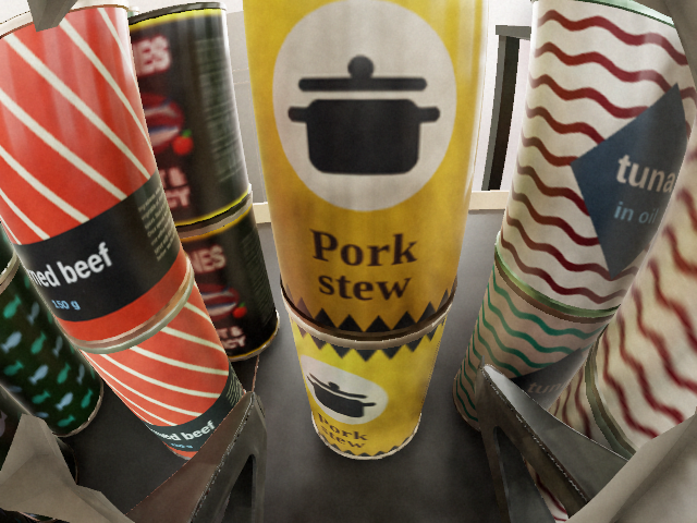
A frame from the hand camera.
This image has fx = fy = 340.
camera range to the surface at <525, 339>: 4 inches
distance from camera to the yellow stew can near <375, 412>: 4 inches
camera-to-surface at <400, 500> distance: 5 inches
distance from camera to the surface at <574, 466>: 2 inches
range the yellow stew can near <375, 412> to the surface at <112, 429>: 6 inches
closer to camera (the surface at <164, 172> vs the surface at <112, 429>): the surface at <164, 172>
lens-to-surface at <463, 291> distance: 9 inches
